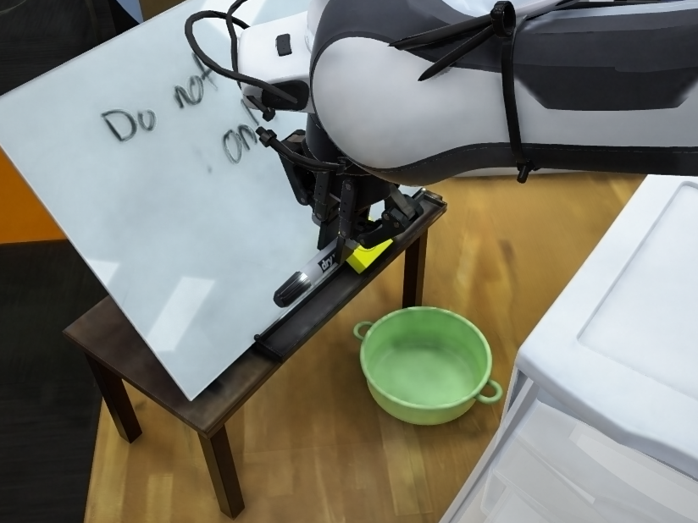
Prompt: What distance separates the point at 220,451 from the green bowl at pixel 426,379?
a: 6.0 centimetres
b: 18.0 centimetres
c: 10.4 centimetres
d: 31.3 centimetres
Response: d

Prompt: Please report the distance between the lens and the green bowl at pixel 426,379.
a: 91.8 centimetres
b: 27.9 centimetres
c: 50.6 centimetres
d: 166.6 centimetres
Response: a

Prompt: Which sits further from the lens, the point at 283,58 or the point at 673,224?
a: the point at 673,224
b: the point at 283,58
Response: a

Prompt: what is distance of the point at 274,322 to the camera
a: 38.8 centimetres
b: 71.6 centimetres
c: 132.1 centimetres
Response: b

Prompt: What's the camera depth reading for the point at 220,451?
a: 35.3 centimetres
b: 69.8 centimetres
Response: b

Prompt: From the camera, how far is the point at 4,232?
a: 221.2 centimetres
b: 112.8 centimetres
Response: a

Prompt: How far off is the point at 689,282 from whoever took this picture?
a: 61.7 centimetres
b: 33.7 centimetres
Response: a

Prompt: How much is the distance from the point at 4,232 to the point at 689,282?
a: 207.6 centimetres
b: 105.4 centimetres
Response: a

